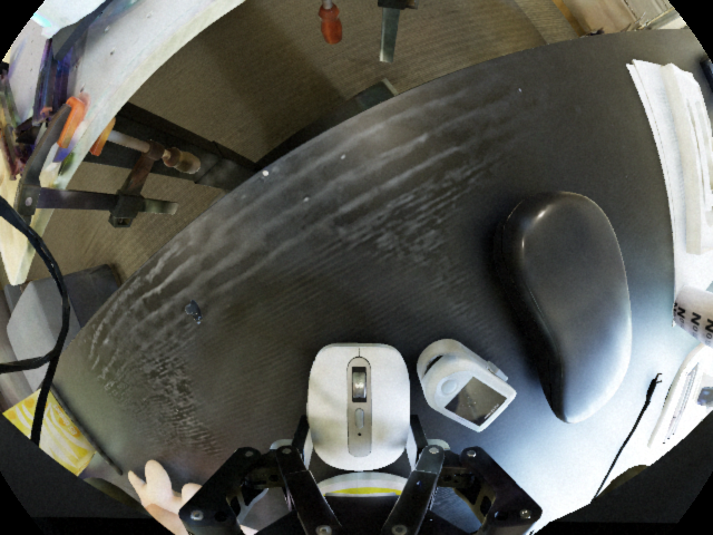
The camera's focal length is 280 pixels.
1. Robot, how far up or down in your own frame do you need to shift to line up with the black cable at (651, 390) in centimeters? Answer in JSON. Count up as positive.
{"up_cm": -3.8}
2. how far till the fingertips are even with the black cable at (651, 390)
Answer in centimeters. Answer in JSON.
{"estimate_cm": 0.5}
3. Tell me the sideways distance I'd have to cover to line up with the black cable at (651, 390). Answer in centimeters. Answer in JSON. Positive means right.
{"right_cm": 33.5}
